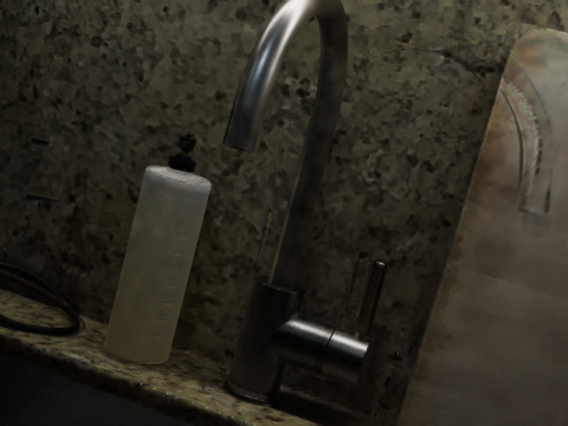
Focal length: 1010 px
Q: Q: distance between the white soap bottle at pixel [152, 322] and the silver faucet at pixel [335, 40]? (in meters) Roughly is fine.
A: I'd say 0.30 m.
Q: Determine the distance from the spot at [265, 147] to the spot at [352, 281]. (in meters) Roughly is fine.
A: Looks like 0.15 m.
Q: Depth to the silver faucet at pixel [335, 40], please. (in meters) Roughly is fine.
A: It's about 0.83 m away.
